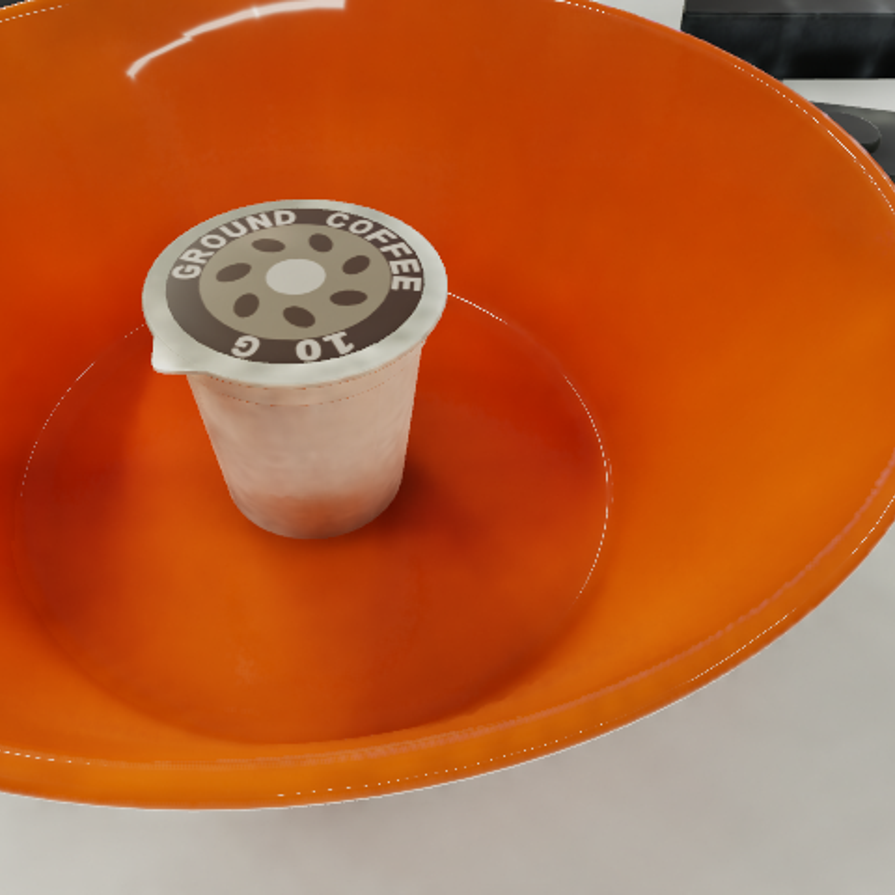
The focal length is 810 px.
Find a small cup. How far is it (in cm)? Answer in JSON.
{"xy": [295, 383], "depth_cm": 11.2}
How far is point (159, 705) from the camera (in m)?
0.128
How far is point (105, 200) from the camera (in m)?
0.177
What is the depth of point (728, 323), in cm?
14.0
